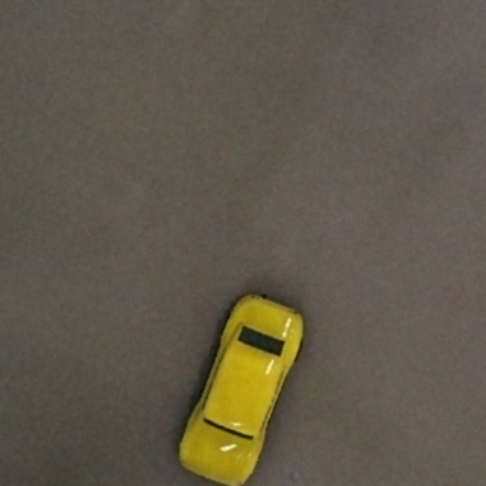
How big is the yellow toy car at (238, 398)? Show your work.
Actual span: about 10.6 cm
Opposite edges: (209, 478), (274, 303)
Apparent span = sqrt((274 - 209)^2 + (478 - 303)^2) = 187 px
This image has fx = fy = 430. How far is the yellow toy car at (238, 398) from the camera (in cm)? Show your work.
Depth = focal length * actual span / apparent span = 430 * 10.6 / 187 = 24.4 cm
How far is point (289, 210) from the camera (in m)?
0.258
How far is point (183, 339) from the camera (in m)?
0.261
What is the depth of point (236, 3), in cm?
25.5
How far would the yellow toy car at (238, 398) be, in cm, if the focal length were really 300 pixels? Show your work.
Depth = focal length * actual span / apparent span = 300 * 10.6 / 187 = 17.0 cm
